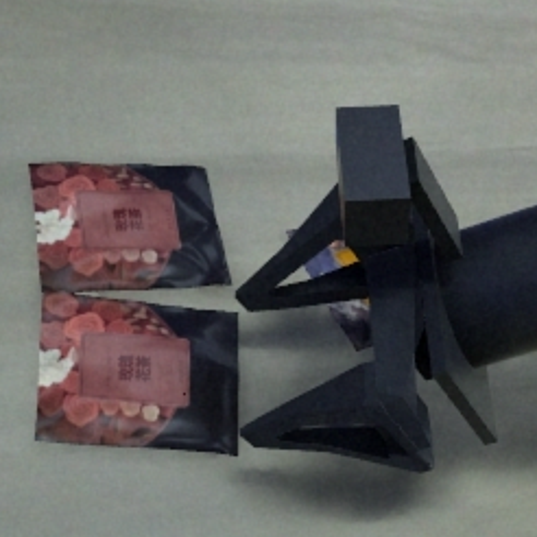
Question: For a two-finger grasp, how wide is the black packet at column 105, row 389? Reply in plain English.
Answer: 3.6 inches or so.

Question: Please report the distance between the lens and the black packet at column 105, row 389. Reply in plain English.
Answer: 19.0 inches or so.

